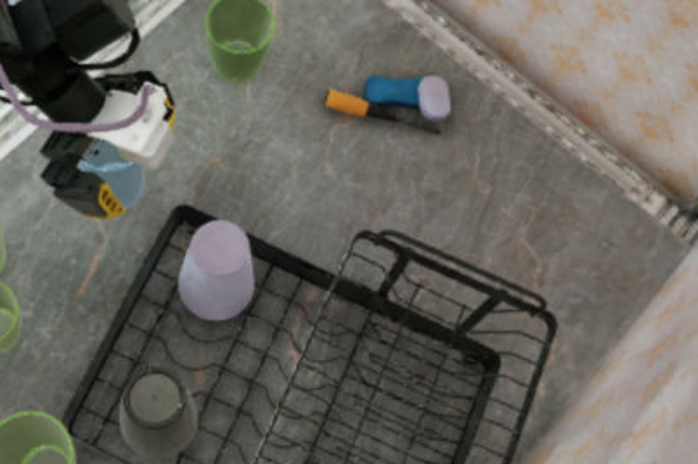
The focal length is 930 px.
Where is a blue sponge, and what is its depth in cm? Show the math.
Position in the image: (394, 94)
Opposite edges: (363, 91), (418, 93)
Apparent span = √((418 - 363)² + (93 - 91)²) = 55 px
Real span ≈ 7.1 cm
Depth = focal length × real span / apparent span = 930 × 7.1 / 55 = 120.1 cm
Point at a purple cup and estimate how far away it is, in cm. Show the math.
Position in the image: (217, 258)
Opposite edges: (180, 270), (252, 270)
Apparent span = 252 - 180 = 72 px
Real span ≈ 8.1 cm
Depth = focal length × real span / apparent span = 930 × 8.1 / 72 = 104.6 cm
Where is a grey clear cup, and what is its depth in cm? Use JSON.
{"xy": [146, 406], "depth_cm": 88.7}
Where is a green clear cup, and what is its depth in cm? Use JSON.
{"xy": [23, 459], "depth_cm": 100.7}
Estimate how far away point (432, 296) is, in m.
1.12
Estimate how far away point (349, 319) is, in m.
1.10
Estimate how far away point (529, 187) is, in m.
1.18
